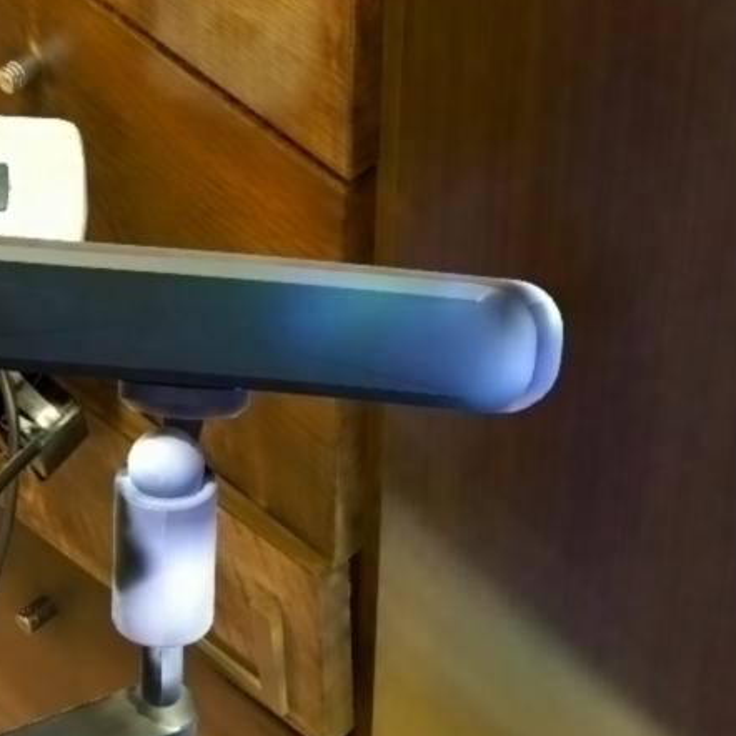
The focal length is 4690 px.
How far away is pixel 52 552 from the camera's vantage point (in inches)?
82.26

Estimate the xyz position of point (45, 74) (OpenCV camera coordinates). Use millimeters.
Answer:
(-128, -117, 1856)

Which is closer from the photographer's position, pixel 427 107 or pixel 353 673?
pixel 427 107

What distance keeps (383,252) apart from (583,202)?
11.9 centimetres

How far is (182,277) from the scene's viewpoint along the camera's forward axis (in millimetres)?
1067

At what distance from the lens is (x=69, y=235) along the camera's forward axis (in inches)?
70.63

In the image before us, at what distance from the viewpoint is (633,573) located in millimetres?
2099

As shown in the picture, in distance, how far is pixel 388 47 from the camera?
169.1 cm

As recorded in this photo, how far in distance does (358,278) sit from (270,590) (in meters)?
0.878

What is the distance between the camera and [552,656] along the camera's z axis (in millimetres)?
2087

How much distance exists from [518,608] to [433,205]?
0.312 meters

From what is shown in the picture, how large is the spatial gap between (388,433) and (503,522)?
137 millimetres

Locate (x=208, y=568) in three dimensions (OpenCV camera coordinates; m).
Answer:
(-0.037, 0.047, 1.097)

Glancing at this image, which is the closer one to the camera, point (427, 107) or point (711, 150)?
point (427, 107)

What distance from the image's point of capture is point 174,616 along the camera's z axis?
109.7 cm

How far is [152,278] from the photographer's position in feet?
3.501

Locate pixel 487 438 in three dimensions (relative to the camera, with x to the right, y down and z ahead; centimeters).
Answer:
(4.9, 2.9, 191.6)

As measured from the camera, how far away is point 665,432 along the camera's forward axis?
2.038 metres

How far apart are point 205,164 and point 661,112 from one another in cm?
19.1

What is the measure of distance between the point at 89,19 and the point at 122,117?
4.5 cm
